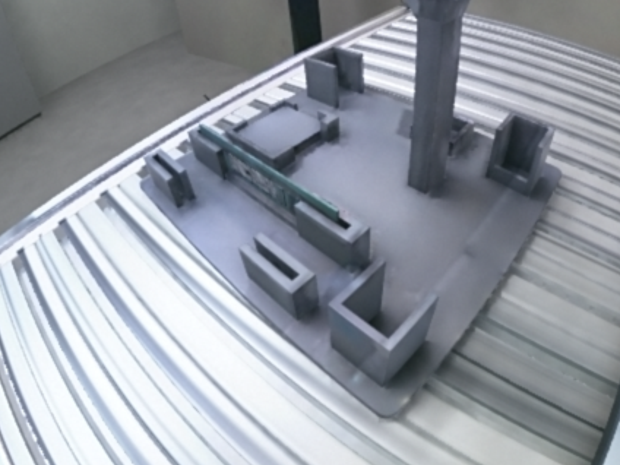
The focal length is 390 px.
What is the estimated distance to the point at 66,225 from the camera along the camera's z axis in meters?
0.256

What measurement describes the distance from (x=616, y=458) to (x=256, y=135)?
11.71 inches

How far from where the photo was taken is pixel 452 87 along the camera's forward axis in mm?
197

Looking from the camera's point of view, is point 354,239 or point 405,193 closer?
point 354,239

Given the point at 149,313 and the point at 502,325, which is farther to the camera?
the point at 149,313

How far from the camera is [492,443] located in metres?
0.142

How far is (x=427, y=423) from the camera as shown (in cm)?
15.3

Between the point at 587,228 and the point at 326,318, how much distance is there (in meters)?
0.175

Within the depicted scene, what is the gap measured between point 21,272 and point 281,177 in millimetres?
214

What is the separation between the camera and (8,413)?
157 millimetres

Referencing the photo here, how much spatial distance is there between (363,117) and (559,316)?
0.211m

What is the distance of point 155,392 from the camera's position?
6.75 inches

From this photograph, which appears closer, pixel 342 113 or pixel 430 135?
pixel 430 135

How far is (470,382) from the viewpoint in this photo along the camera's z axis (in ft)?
0.534

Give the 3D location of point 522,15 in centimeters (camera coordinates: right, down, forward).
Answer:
(76.8, -73.3, 109.1)

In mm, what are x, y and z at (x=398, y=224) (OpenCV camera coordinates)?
(52, -4, 226)

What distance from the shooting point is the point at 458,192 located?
0.784ft
